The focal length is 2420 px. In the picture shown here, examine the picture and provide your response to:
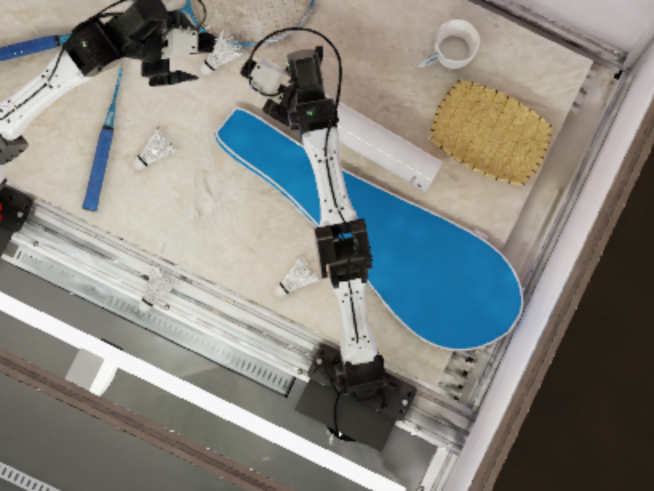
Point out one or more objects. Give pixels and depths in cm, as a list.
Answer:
- blue badminton racket bag (426, 293): 454.8 cm
- yellow brown woven basket (518, 162): 458.9 cm
- white shuttlecock tube (416, 165): 450.3 cm

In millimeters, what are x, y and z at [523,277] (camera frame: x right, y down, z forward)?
(376, 61, 4629)

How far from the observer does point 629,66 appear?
4657 millimetres

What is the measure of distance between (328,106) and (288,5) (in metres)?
0.423

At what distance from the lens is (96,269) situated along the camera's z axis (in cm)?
456.8

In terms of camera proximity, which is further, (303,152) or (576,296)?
(303,152)

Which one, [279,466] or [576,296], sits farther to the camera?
[279,466]

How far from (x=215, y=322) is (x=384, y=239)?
0.355 meters

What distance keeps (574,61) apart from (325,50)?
1.569 ft

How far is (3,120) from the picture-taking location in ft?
13.508

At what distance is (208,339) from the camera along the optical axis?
4555 mm

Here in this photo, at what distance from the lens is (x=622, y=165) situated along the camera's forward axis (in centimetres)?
362.8

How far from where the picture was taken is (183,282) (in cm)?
456.7

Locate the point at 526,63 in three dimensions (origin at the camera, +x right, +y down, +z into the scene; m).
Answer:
(0.382, -0.349, 4.625)

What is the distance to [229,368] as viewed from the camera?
455.7cm

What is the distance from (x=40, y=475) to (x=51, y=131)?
64.6cm

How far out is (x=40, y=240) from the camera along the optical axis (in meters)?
4.571

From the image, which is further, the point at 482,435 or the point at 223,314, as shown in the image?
the point at 223,314
